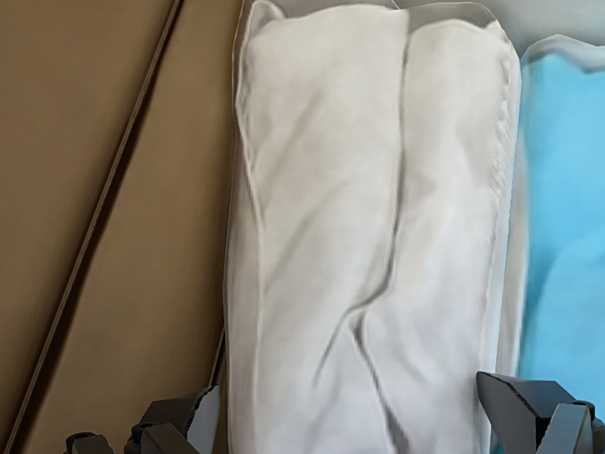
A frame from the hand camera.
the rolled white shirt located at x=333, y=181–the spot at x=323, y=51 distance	5.4 centimetres.
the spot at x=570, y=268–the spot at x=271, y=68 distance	13.2 centimetres.
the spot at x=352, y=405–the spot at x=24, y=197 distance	10.9 centimetres.
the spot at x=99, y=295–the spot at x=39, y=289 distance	2.3 centimetres.
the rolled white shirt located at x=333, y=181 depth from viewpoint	26.2 centimetres.
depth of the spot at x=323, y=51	28.1 centimetres.
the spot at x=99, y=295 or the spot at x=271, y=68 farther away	The spot at x=271, y=68.
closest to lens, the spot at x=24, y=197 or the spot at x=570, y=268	The spot at x=24, y=197.
